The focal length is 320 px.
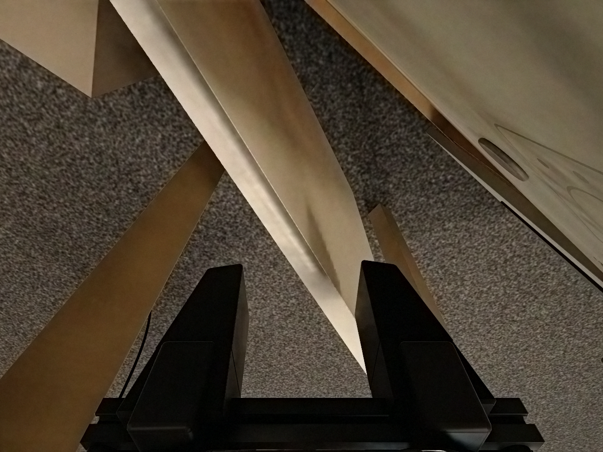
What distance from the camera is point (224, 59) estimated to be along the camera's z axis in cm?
11.0

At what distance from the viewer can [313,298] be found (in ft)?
2.35

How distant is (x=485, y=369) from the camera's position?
2.809 feet

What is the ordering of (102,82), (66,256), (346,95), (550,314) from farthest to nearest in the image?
(550,314)
(66,256)
(346,95)
(102,82)

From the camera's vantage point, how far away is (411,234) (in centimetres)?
62.7

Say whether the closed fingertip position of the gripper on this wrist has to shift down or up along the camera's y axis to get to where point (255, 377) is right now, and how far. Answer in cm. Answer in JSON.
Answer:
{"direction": "down", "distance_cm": 38.5}

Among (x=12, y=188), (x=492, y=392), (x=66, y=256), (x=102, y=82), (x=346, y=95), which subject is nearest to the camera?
(x=102, y=82)

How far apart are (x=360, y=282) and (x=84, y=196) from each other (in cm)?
63.5

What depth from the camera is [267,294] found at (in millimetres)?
712

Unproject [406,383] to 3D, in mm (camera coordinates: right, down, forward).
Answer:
(24, 35, 72)

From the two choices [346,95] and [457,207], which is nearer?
[346,95]

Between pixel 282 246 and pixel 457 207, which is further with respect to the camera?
pixel 457 207

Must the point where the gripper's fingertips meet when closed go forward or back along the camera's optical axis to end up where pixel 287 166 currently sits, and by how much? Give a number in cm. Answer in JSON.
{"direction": "forward", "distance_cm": 2.4}

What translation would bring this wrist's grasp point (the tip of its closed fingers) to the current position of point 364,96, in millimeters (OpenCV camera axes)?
(95, -226, 384)

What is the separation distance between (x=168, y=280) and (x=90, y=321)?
1.981 ft

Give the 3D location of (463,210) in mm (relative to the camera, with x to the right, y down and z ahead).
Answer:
(302, -29, 599)

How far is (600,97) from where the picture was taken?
0.02 meters

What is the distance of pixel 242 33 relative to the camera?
0.530 feet

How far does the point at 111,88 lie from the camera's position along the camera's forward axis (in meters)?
0.20

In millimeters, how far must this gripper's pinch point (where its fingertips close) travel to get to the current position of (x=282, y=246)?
22

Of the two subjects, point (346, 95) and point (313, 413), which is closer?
point (313, 413)

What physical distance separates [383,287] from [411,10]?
0.07 m

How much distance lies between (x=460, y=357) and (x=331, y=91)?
0.47 meters

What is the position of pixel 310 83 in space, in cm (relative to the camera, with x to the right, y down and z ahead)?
(1.4, -21.5, 48.3)

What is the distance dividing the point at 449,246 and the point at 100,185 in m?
0.67

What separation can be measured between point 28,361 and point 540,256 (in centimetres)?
79.8

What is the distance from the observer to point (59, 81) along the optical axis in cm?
48.1
